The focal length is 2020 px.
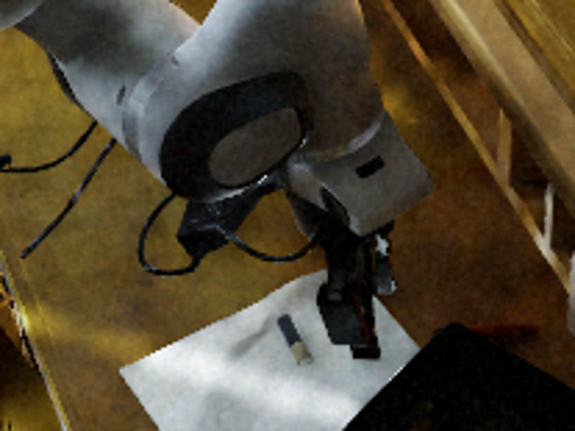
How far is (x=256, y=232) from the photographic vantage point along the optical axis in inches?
68.65

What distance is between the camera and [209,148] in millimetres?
1280

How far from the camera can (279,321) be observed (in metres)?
1.656

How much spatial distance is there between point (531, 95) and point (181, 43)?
231mm

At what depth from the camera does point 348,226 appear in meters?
1.364

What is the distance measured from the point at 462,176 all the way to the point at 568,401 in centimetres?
29.9

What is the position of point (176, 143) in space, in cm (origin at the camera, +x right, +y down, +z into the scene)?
(-7.0, -4.6, 128.1)

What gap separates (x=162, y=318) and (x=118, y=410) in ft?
0.327

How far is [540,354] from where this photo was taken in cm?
163.3

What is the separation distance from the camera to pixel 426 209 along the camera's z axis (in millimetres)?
1750

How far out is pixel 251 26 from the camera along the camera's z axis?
50.64 inches

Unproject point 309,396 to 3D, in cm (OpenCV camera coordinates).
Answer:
(1.8, 14.4, 161.4)

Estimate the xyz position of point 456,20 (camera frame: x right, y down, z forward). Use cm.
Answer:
(11.6, -13.3, 137.6)

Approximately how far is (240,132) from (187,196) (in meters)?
0.059

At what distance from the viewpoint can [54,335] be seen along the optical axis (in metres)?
1.678

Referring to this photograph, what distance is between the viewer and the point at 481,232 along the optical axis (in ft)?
5.671
